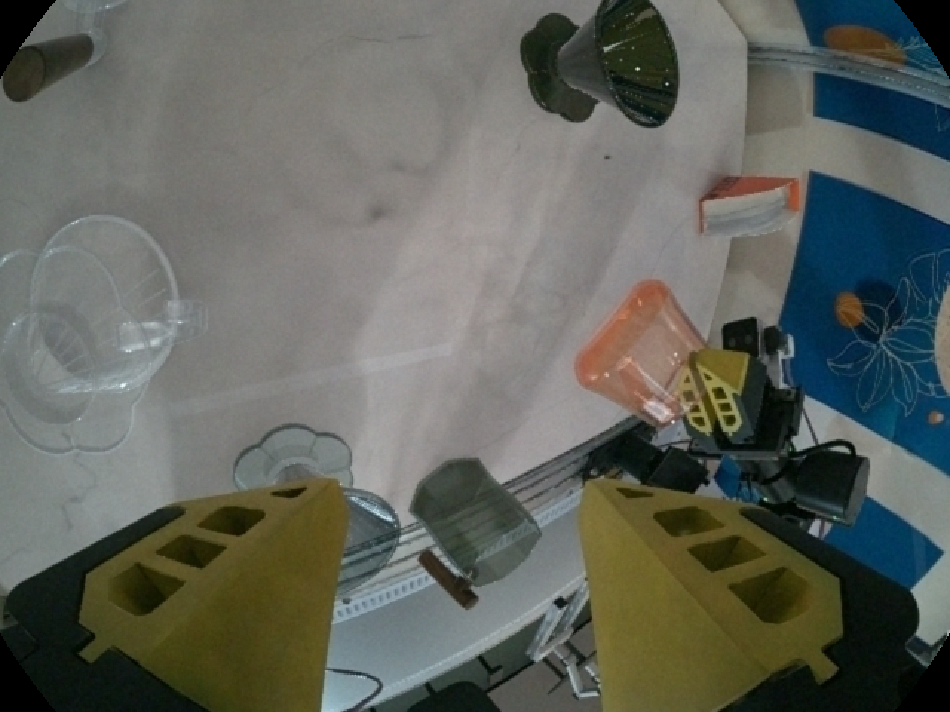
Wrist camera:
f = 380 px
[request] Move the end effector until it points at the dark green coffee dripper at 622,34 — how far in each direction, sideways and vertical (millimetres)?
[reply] 116 mm right / 208 mm up
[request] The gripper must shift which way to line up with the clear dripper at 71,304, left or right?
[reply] left
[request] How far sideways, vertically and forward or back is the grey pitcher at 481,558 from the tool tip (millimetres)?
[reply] 9 mm right / 262 mm down / 171 mm forward
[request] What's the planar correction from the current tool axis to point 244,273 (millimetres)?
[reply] 133 mm left / 30 mm up
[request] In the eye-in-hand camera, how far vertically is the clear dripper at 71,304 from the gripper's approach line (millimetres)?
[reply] 46 mm up
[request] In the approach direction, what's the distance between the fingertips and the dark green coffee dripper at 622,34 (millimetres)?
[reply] 220 mm
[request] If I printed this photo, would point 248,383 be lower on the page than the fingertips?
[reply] no
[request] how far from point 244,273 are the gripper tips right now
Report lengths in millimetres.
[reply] 189 mm
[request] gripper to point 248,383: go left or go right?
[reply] left
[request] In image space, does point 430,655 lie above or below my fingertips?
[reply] below
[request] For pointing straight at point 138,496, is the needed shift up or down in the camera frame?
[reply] down
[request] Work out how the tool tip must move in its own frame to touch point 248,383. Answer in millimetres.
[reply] 145 mm left / 41 mm down / 128 mm forward
